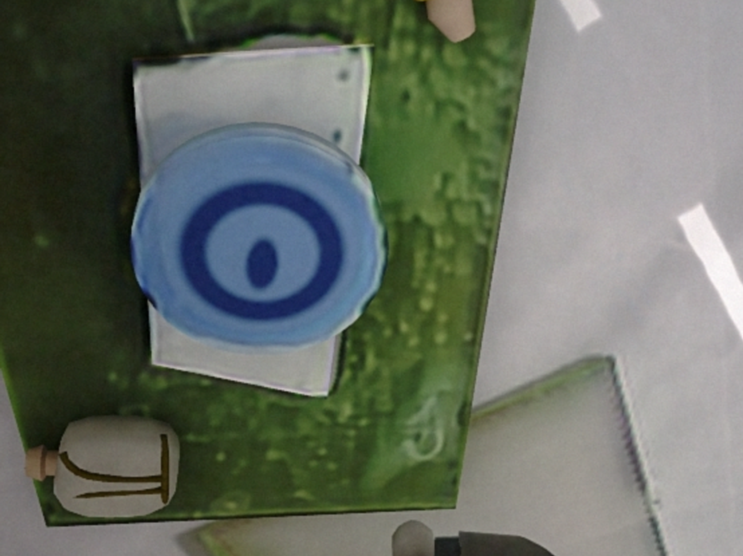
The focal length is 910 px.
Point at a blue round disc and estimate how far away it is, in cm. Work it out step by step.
Location: (239, 241)
Endpoints: (131, 238), (387, 238)
Apparent size = 387 - 131 = 256 px
Real size ≈ 2.9 cm
Depth = focal length · real size / apparent size = 910 · 2.9 / 256 = 10.3 cm
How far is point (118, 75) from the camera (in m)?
0.097
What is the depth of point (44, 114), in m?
0.098
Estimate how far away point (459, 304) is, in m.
0.123
